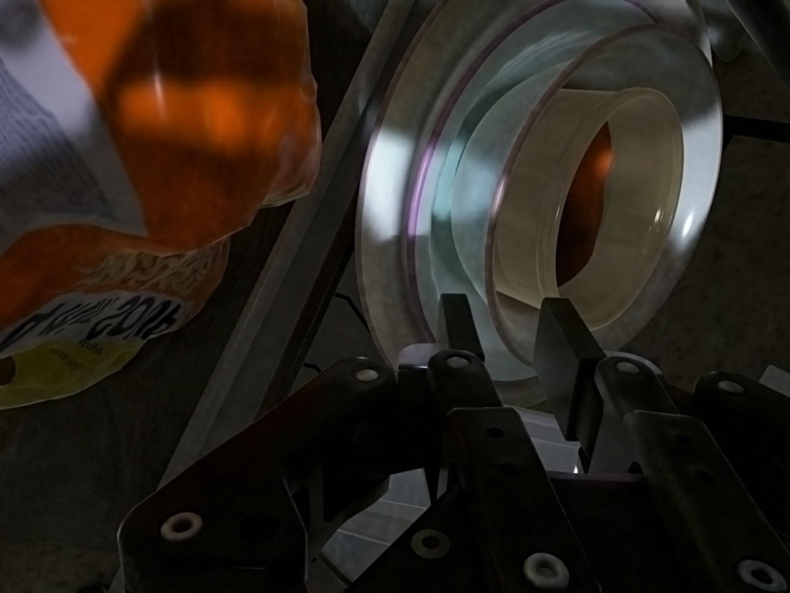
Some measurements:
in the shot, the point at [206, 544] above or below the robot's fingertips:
below
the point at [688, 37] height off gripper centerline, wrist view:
7.5 centimetres up
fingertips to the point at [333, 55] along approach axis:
16.3 centimetres
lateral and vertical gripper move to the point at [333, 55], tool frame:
5.8 centimetres left and 6.7 centimetres up
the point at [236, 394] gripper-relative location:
10.7 centimetres left, 8.7 centimetres down and 10.6 centimetres forward
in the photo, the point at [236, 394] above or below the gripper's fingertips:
below
